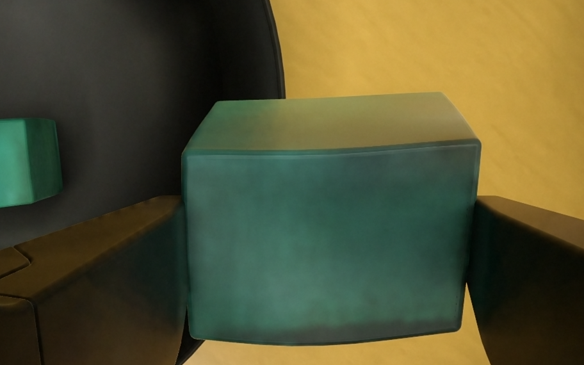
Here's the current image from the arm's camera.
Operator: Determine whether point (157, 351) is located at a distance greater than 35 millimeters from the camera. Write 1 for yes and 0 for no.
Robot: 1
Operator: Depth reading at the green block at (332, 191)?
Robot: The camera is 99 millimeters from the green block at (332, 191).
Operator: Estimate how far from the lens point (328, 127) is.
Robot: I'd say 109 millimeters.
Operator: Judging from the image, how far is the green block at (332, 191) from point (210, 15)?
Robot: ~124 millimeters
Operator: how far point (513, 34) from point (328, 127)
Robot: About 145 millimeters apart.
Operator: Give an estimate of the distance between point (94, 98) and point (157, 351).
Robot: Estimated: 157 millimeters.
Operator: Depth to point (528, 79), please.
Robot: I'd estimate 236 millimeters.
